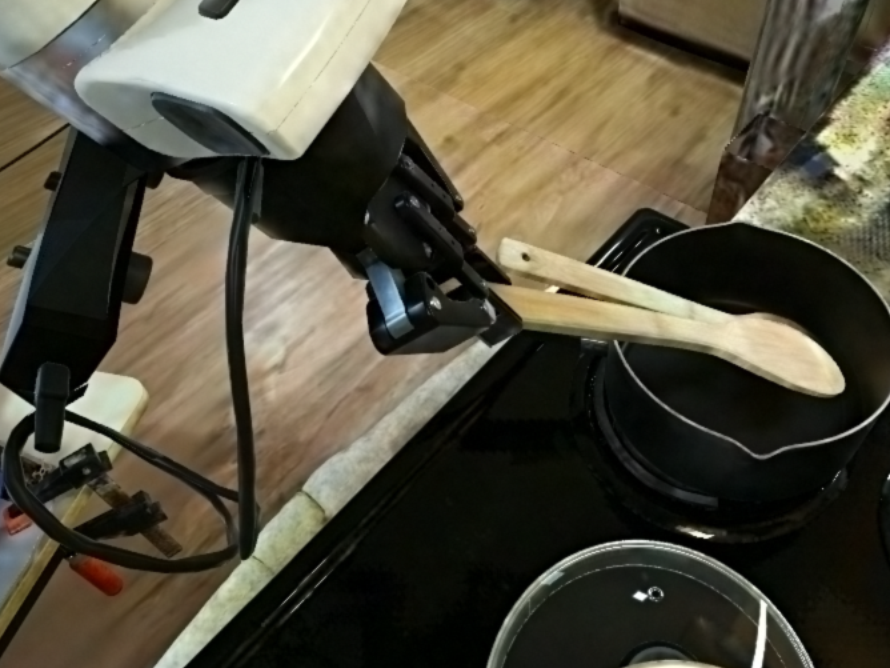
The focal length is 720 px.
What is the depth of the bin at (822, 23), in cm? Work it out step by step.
True size ≈ 22.3 cm
Edges: (761, 23), (851, 46)
Apparent size = √((851 − 761)² + (46 − 23)²) = 93 px
Depth = focal length × true size / apparent size = 720 × 22.3 / 93 = 172.6 cm
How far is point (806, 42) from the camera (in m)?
1.71
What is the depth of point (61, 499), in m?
0.72
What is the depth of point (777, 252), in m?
0.59
